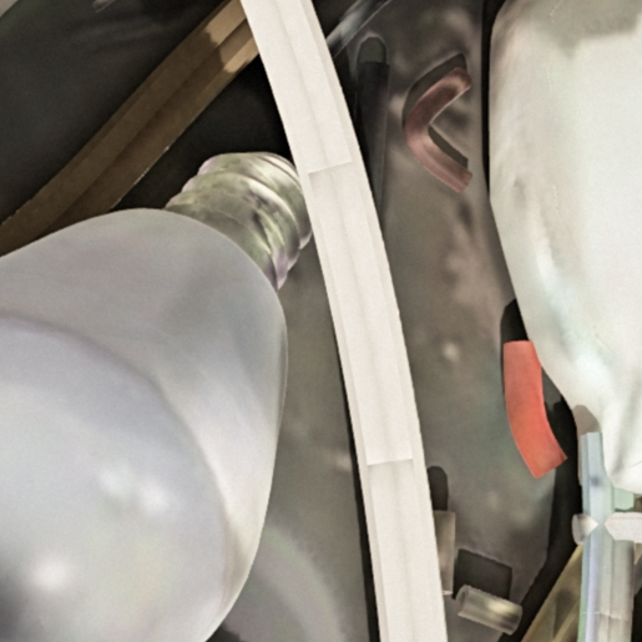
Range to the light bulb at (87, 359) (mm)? 458 millimetres
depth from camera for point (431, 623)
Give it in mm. 501 millimetres
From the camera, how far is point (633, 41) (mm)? 529 millimetres
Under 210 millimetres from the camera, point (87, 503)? no
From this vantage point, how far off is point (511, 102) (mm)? 526 millimetres
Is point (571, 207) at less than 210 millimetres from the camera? no
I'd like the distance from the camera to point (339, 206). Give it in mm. 502 millimetres
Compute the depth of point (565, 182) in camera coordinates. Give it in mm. 522 millimetres
